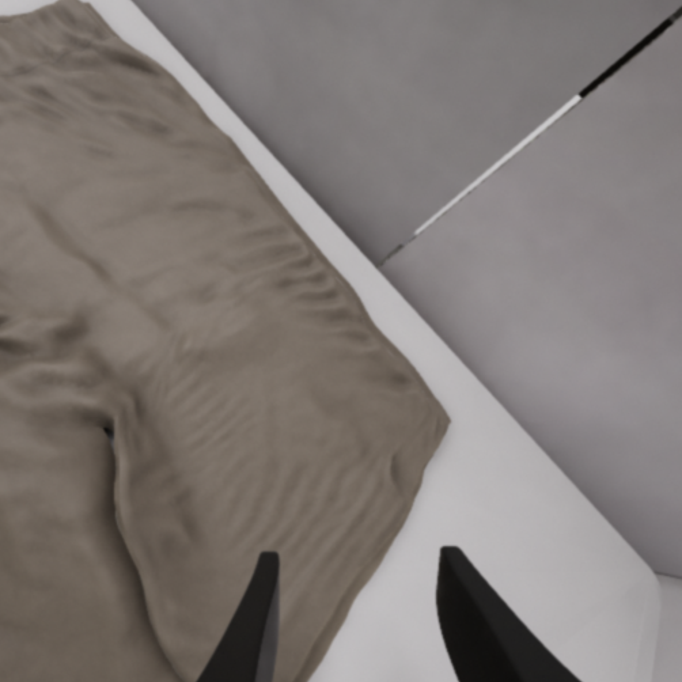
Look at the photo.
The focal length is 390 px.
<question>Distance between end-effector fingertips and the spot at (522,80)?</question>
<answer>9.9 inches</answer>
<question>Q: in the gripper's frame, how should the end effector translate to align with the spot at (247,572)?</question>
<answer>Left: 2.0 inches and down: 4.0 inches</answer>
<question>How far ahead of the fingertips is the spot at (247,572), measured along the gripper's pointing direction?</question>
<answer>3.8 inches</answer>
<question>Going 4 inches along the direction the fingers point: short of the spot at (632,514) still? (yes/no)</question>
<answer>Yes</answer>
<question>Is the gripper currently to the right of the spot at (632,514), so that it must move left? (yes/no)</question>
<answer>No</answer>
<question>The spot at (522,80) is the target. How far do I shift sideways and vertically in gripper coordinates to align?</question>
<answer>Right: 4.1 inches and up: 7.1 inches</answer>
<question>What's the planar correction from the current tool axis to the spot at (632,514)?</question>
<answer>Right: 10.7 inches and down: 5.7 inches</answer>
